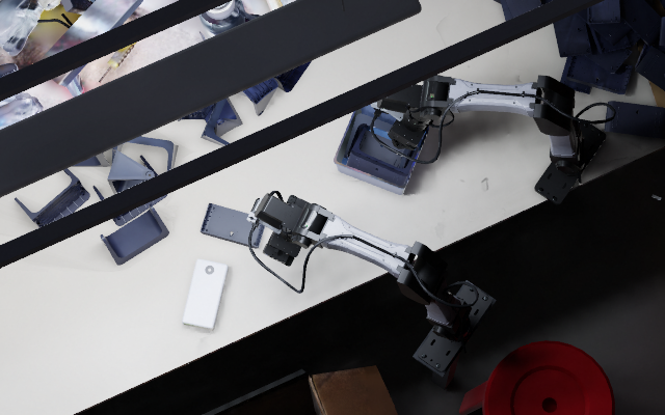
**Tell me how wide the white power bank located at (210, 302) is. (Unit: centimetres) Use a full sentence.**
To grasp the white power bank located at (210, 302), the gripper must open about 7 centimetres.

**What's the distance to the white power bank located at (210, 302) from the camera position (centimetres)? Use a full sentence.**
The white power bank located at (210, 302) is at a depth of 402 centimetres.

